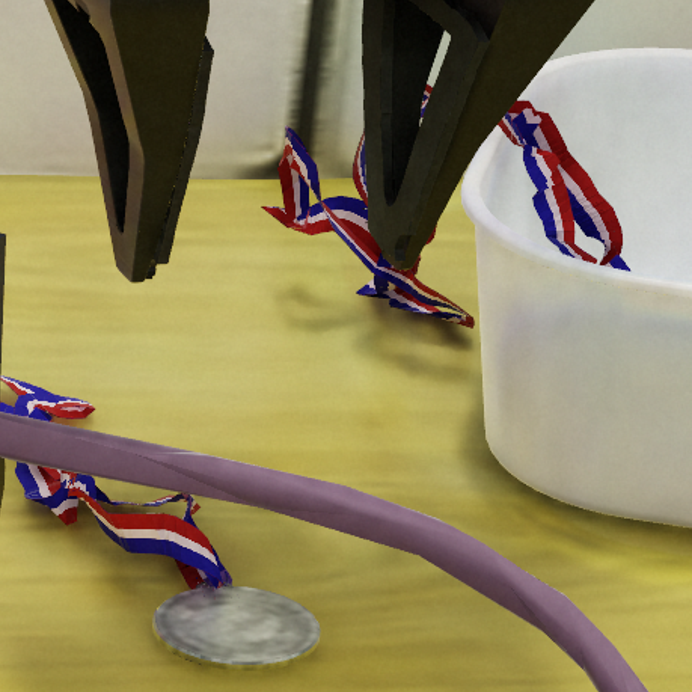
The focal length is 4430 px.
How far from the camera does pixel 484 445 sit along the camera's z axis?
107.1 cm

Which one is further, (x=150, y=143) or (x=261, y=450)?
(x=261, y=450)

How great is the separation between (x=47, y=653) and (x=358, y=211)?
215mm

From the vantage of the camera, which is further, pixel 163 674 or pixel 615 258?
pixel 615 258

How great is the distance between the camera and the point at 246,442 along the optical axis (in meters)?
1.061

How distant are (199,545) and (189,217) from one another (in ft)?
0.721

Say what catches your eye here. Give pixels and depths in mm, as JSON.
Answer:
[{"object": "silver medal", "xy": [261, 641], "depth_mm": 961}]

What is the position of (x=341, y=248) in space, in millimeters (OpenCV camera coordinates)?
(-1, -26, 1179)

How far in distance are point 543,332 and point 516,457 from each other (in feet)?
0.126

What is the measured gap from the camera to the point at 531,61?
0.904m

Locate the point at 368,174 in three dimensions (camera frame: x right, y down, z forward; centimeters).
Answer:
(0.5, -3.7, 94.6)

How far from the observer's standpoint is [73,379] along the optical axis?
1087mm

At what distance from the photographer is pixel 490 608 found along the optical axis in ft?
3.252

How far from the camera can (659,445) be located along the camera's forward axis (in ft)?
3.356

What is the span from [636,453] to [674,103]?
0.490ft

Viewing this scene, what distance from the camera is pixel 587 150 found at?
114.0 centimetres

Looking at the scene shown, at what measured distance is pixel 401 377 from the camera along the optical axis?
1104 millimetres

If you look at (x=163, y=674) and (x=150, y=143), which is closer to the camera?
(x=150, y=143)
